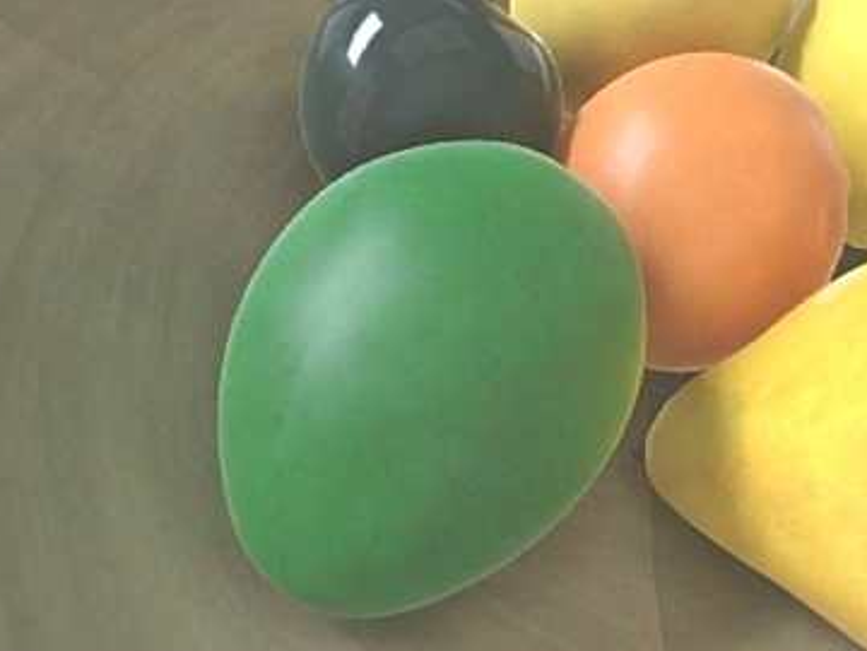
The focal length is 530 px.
Question: how wide the green lime located at (350, 360) is?
a: 3.4cm b: 5.8cm c: 2.0cm d: 1.2cm
Answer: b

Question: Where along the depth axis is the green lime located at (350, 360), counting from the camera?
a: 11.5cm b: 3.3cm c: 1.8cm d: 6.2cm
Answer: d

